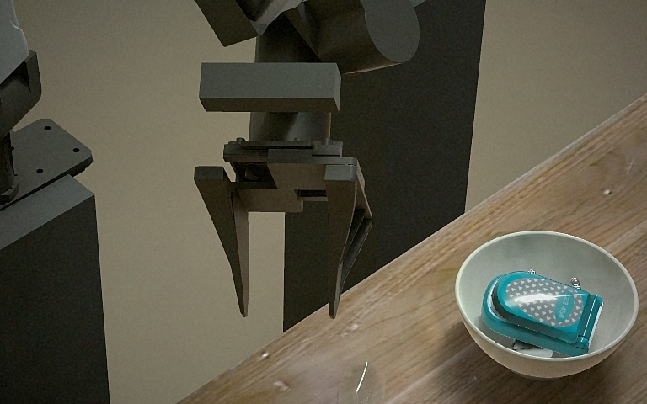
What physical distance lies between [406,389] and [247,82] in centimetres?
33.5

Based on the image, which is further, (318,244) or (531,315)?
(318,244)

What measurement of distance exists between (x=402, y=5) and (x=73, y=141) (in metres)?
0.461

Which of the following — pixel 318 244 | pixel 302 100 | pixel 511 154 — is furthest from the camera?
pixel 511 154

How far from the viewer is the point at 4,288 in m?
1.648

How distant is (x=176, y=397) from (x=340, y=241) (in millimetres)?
1348

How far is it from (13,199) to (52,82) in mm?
1515

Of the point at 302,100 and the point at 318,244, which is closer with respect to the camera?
the point at 302,100

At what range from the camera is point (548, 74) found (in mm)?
3194

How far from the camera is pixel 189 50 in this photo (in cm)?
321.6

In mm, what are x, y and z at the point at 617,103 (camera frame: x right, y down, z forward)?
(472, -157, 3143)

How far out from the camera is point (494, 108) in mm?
3128

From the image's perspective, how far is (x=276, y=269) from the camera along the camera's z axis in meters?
2.846

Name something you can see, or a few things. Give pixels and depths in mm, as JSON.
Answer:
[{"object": "teal flip phone", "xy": [512, 306], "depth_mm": 1491}]

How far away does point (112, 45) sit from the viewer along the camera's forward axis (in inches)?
126.88

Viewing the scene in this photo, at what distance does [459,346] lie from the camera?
5.079ft

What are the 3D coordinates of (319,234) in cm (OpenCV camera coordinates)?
(-0.4, 3.5, 213.3)

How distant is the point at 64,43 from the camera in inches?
126.89
